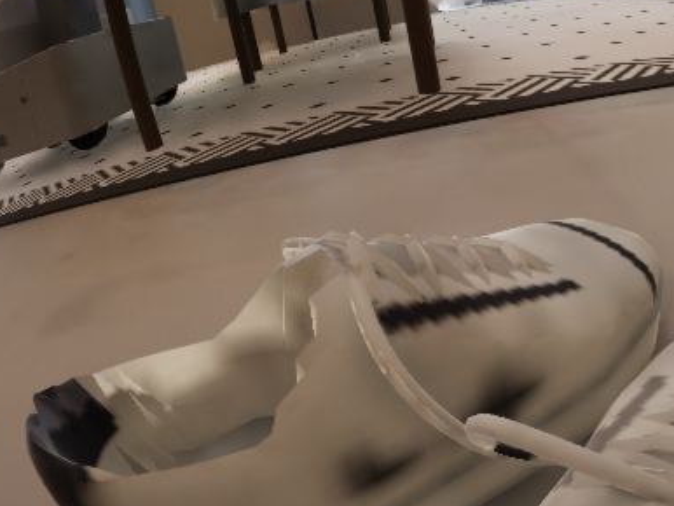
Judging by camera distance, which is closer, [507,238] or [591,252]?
[591,252]

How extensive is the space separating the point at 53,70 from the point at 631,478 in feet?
3.439

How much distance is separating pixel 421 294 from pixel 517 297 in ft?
0.117

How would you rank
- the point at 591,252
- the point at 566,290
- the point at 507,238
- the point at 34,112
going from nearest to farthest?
the point at 566,290, the point at 591,252, the point at 507,238, the point at 34,112

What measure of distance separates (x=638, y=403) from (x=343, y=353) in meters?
0.084

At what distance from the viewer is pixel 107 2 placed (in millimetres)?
675

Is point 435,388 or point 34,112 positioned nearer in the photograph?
point 435,388

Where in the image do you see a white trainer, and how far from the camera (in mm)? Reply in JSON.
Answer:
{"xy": [262, 449], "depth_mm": 122}

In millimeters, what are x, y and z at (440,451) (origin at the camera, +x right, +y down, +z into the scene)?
(29, 62, 137)

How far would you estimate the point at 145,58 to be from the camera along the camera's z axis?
3.459 feet

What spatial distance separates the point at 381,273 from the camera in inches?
5.43

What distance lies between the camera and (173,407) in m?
0.168

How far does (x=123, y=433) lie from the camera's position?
0.508ft

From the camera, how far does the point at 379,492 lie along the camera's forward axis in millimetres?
133

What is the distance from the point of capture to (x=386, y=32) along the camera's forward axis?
1372mm

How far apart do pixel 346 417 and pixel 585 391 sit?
9.0 centimetres

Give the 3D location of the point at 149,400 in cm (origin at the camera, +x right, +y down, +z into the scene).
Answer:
(-7.0, 5.4, 16.2)

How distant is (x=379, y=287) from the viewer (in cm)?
13.2
